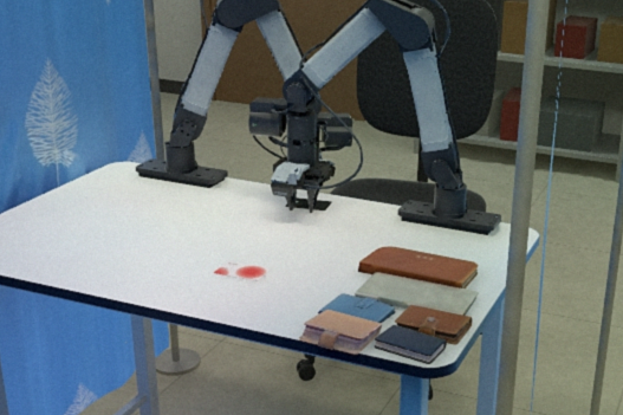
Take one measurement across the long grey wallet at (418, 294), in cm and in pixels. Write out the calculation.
Actual span ≈ 18.9 cm
Opposite edges: (363, 284), (471, 305)
Span in the image = sqrt((471 - 363)^2 + (305 - 284)^2) = 110 px
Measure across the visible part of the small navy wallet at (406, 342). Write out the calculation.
Actual span ≈ 9.7 cm
Opposite edges: (379, 334), (441, 353)
Span in the image = sqrt((441 - 379)^2 + (353 - 334)^2) = 65 px
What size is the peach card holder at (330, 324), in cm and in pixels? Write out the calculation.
Actual span ≈ 10.6 cm
Opposite edges: (304, 322), (372, 340)
Span in the image = sqrt((372 - 304)^2 + (340 - 322)^2) = 70 px
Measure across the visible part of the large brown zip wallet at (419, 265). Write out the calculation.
Actual span ≈ 20.1 cm
Opposite edges: (364, 257), (477, 275)
Span in the image = sqrt((477 - 364)^2 + (275 - 257)^2) = 114 px
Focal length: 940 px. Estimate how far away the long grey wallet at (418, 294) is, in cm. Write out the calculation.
Distance = focal length * actual span / span in the image = 940 * 18.9 / 110 = 161.5 cm
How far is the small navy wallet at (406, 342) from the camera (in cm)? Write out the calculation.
Distance = focal length * actual span / span in the image = 940 * 9.7 / 65 = 140.3 cm
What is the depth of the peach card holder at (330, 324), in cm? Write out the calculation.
Distance = focal length * actual span / span in the image = 940 * 10.6 / 70 = 142.3 cm
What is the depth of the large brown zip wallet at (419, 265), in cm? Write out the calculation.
Distance = focal length * actual span / span in the image = 940 * 20.1 / 114 = 165.7 cm
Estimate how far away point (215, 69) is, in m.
1.981
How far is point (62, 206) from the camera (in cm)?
190.7
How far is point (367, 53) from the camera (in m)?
2.809
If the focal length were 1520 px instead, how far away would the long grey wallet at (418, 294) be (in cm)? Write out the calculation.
Distance = focal length * actual span / span in the image = 1520 * 18.9 / 110 = 261.2 cm
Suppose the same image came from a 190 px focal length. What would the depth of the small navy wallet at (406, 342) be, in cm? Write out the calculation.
Distance = focal length * actual span / span in the image = 190 * 9.7 / 65 = 28.4 cm
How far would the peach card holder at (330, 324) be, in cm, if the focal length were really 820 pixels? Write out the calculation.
Distance = focal length * actual span / span in the image = 820 * 10.6 / 70 = 124.2 cm
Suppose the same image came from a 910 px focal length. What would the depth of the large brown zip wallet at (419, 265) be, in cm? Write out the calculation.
Distance = focal length * actual span / span in the image = 910 * 20.1 / 114 = 160.4 cm
